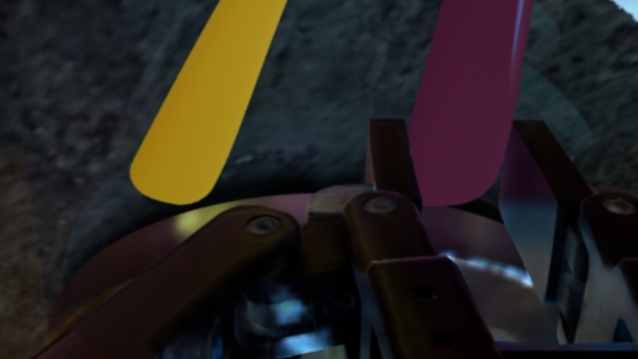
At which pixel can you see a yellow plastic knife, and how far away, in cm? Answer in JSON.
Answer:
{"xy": [241, 47], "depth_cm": 17.6}

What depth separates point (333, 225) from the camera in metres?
0.131

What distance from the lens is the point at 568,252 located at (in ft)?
0.436

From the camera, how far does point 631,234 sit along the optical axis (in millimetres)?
117

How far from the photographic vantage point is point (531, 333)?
23.3 centimetres

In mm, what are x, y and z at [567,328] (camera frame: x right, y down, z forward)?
(41, 25, 134)

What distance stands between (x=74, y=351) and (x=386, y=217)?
0.050 m

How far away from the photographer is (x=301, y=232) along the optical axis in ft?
0.390

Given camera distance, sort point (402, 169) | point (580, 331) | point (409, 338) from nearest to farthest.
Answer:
point (409, 338)
point (580, 331)
point (402, 169)

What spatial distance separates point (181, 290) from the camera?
10.4 centimetres

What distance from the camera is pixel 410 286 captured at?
0.319 ft

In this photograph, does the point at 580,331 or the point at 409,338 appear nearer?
the point at 409,338

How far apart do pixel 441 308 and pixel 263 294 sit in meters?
0.033

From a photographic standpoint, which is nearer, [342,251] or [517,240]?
[342,251]

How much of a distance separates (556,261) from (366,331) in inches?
1.87

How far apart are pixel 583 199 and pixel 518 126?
0.102 ft

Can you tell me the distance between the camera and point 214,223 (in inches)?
4.71

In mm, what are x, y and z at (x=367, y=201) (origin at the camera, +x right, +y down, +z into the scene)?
(8, 3, 127)
